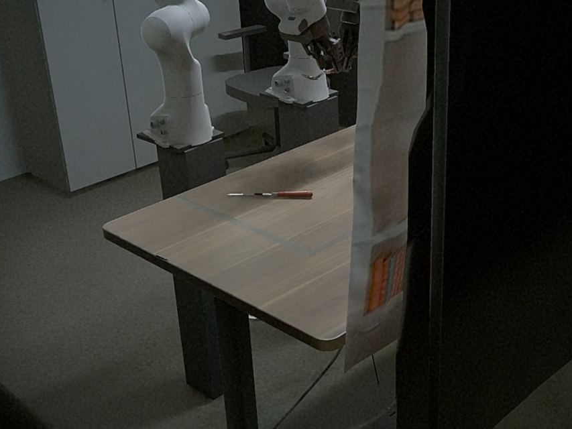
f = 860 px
less depth (the point at (6, 287) vs the red handled utensil at (301, 194)):
The red handled utensil at (301, 194)
further back: the point at (381, 74) or the point at (131, 336):
The point at (131, 336)
closer one (the point at (171, 334), the point at (185, 80)):
The point at (185, 80)
the point at (386, 57) observed depth:
1.35 m
the point at (566, 41) distance from lens:
1.77 m
3D distance between the red handled utensil at (301, 194) and the point at (6, 287):
1.94 m
the point at (566, 41) / the point at (171, 334) distance:
1.91 m
the point at (185, 80) to the point at (131, 336) straight line:
1.18 m
